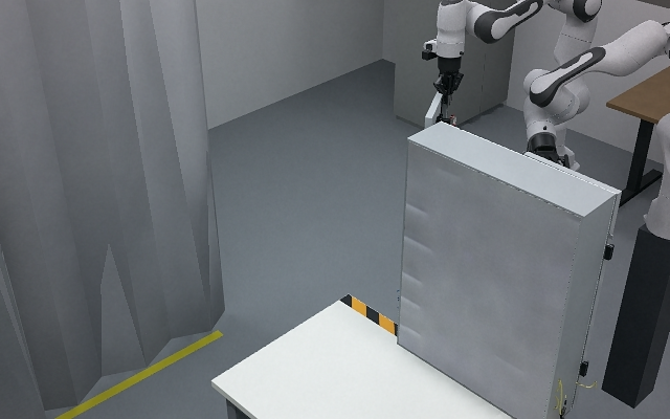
Need to know how much deeper the spot at x=185, y=27 is than the spot at x=567, y=287.
[A] 1.79 m
[B] 2.86 m
[C] 1.12 m
=> [C] 1.12 m
Need to know how much deeper the spot at x=125, y=279 is than the spot at x=532, y=311.
[A] 1.30 m
[B] 2.03 m
=> [A] 1.30 m
What is the direct line distance between the spot at x=567, y=287 and the spot at x=98, y=279?
[A] 3.30 m
[B] 2.17 m
=> [B] 2.17 m
the depth at the spot at x=98, y=279?
[A] 7.34 m
[B] 3.68 m
=> [B] 3.68 m
depth from camera for the spot at x=141, y=134
[A] 3.57 m
[B] 6.88 m
[C] 1.86 m
[D] 0.96 m
=> [A] 3.57 m
